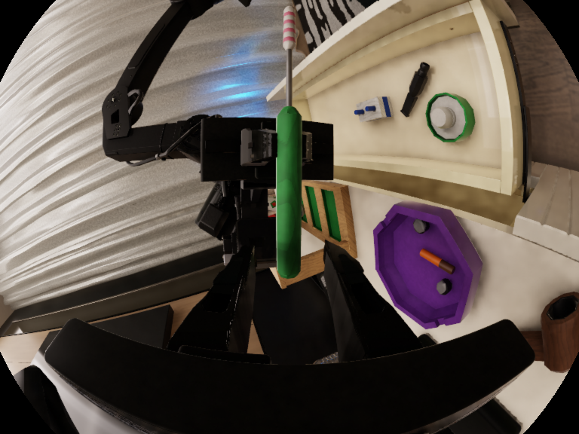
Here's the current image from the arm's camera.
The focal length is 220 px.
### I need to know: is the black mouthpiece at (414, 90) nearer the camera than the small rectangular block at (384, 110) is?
Yes.

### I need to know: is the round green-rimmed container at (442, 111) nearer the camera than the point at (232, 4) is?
Yes.

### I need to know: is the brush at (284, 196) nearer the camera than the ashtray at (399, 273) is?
Yes.

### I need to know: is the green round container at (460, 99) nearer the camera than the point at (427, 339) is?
Yes.

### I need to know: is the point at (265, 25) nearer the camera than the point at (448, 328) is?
No.

